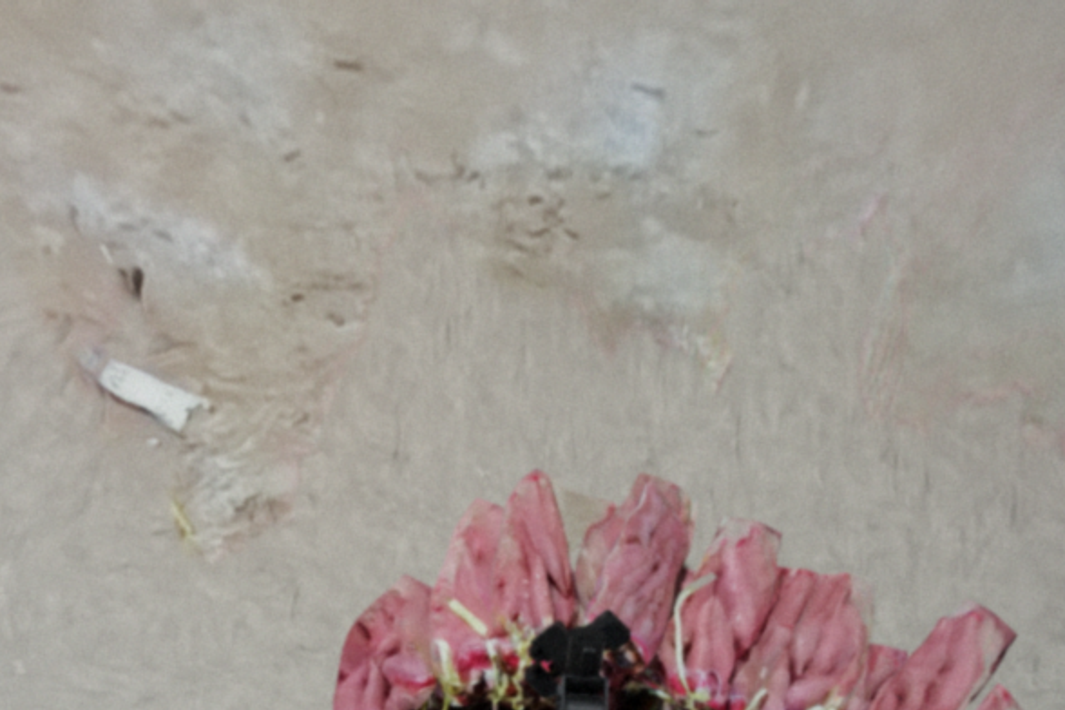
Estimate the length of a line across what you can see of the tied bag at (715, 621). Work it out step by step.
Physical size ≈ 14.2 cm
Edges: (675, 603), (747, 637)
Size in the image = √((747 − 675)² + (637 − 603)²) = 80 px
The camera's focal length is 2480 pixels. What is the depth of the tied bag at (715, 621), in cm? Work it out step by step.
Distance from the camera = focal length × physical size ÷ size in the image = 2480 × 14.2 ÷ 80 = 440.2 cm
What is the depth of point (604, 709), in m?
3.922
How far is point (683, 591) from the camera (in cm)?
421.9
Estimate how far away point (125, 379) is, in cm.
491.4
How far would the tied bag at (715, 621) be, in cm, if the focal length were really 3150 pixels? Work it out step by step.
Distance from the camera = focal length × physical size ÷ size in the image = 3150 × 14.2 ÷ 80 = 559.1 cm
